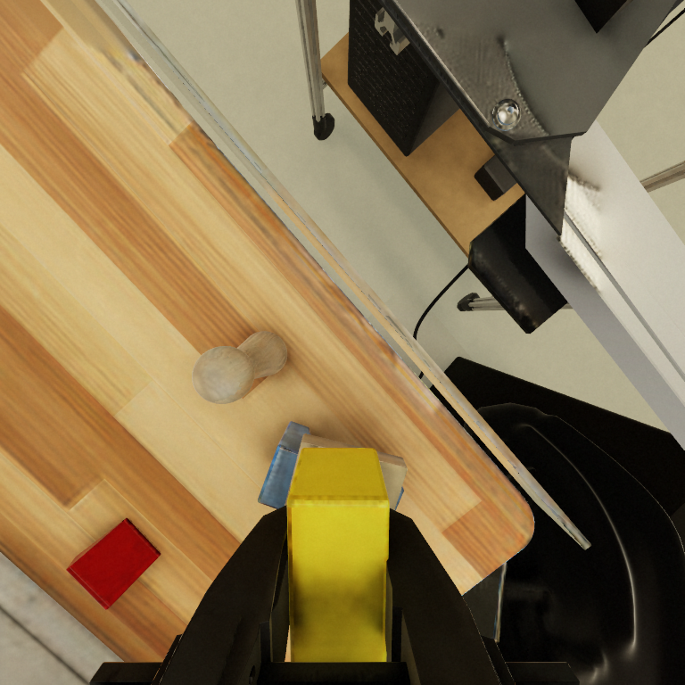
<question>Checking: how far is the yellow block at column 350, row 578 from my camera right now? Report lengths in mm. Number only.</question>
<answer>74</answer>
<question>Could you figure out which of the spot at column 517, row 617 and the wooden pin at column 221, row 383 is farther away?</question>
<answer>spot at column 517, row 617</answer>
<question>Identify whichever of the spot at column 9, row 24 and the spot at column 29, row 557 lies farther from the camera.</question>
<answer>spot at column 29, row 557</answer>
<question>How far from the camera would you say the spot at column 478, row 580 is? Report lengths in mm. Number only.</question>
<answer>158</answer>
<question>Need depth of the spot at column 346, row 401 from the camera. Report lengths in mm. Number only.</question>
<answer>146</answer>
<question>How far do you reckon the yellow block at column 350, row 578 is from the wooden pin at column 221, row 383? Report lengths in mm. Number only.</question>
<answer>66</answer>
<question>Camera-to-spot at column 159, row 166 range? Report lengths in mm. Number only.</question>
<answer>133</answer>
